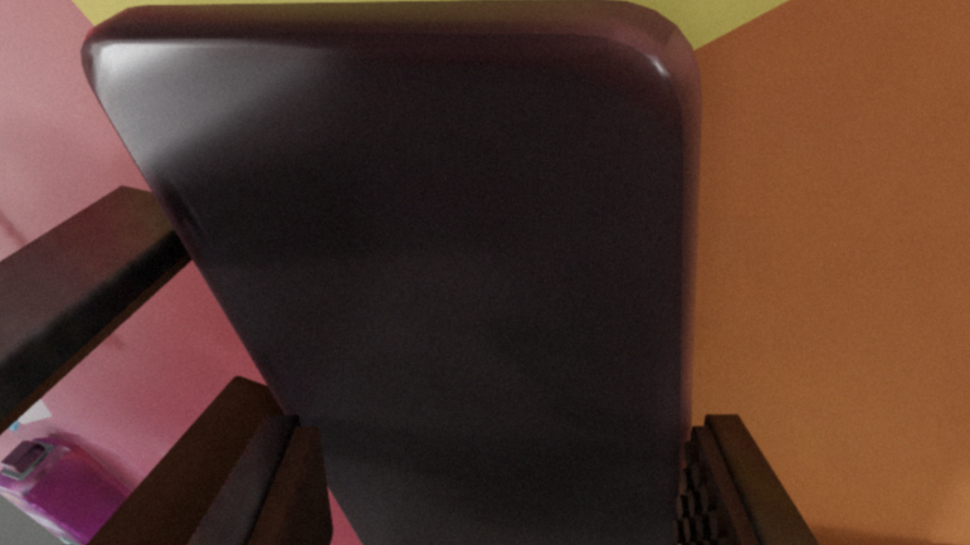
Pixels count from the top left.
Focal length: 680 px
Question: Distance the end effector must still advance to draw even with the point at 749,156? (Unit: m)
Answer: ~0.017m

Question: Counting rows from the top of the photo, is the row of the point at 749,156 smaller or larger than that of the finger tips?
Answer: smaller

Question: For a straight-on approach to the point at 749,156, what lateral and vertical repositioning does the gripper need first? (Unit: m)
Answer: right: 0.035m, up: 0.041m

